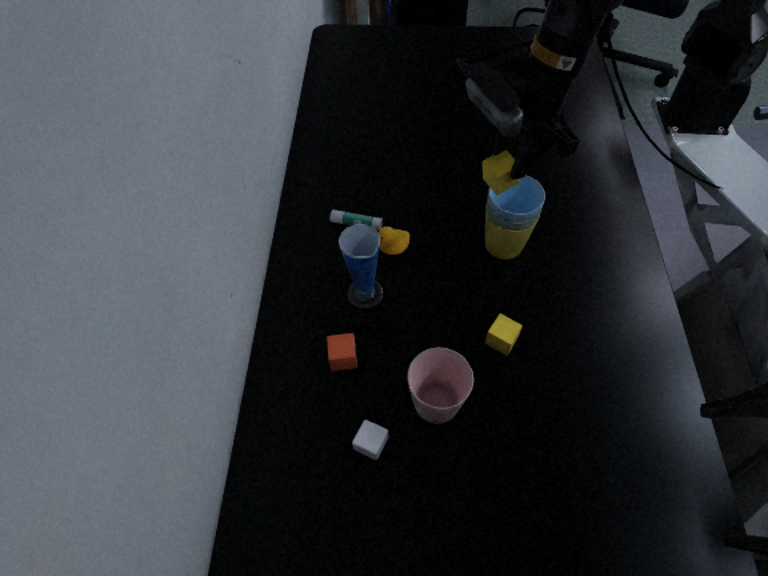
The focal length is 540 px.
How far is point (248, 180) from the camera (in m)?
0.713
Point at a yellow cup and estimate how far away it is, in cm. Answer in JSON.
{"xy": [498, 242], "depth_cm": 76.8}
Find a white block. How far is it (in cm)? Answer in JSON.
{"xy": [368, 443], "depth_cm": 63.1}
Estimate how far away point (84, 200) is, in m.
0.354
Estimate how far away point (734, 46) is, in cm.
72.3
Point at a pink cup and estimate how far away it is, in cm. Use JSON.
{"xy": [448, 380], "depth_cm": 68.4}
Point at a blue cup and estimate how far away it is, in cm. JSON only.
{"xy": [363, 244], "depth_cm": 71.5}
